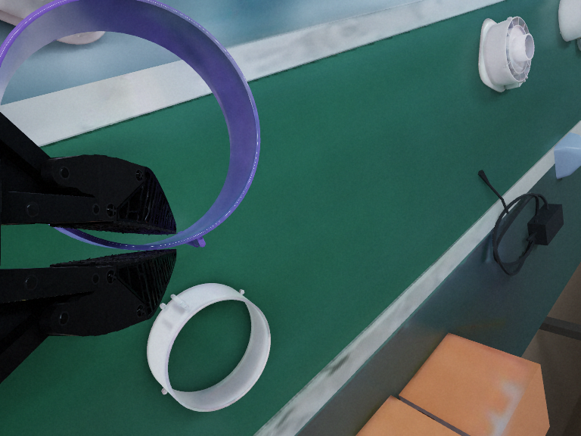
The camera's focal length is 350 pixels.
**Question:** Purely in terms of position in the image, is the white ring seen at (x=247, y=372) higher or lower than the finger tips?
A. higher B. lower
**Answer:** B.

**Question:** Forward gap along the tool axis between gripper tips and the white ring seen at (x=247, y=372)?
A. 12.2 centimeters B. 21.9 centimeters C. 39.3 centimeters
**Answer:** B.

